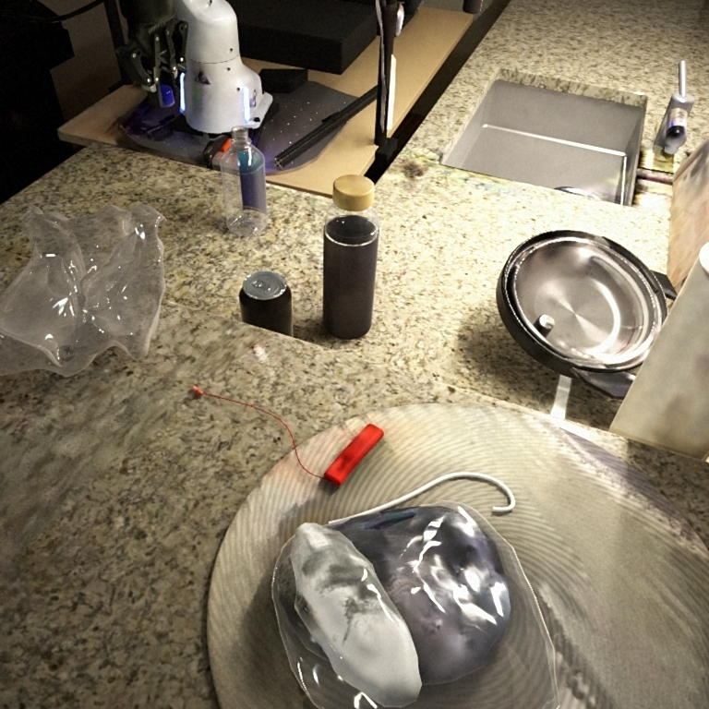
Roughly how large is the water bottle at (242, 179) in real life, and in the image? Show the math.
Physical span ≈ 17.5 cm
Opposite edges: (240, 125), (246, 236)
Span in the image = √((246 - 240)² + (236 - 125)²) = 111 px
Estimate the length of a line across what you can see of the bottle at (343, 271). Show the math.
Physical span ≈ 6.9 cm
Opposite edges: (323, 271), (375, 271)
Span in the image = 375 - 323 = 52 px
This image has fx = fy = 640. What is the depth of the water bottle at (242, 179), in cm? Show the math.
Distance from the camera = focal length · physical span / span in the image = 640 · 17.5 / 111 = 100.9 cm
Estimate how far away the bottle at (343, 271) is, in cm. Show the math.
Distance from the camera = focal length · physical span / span in the image = 640 · 6.9 / 52 = 84.9 cm
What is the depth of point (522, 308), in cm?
87.3
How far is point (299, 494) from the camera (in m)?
0.59
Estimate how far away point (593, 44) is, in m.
1.81
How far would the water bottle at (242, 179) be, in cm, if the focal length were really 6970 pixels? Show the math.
Distance from the camera = focal length · physical span / span in the image = 6970 · 17.5 / 111 = 1098.9 cm
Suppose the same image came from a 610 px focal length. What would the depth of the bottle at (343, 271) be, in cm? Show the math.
Distance from the camera = focal length · physical span / span in the image = 610 · 6.9 / 52 = 80.9 cm
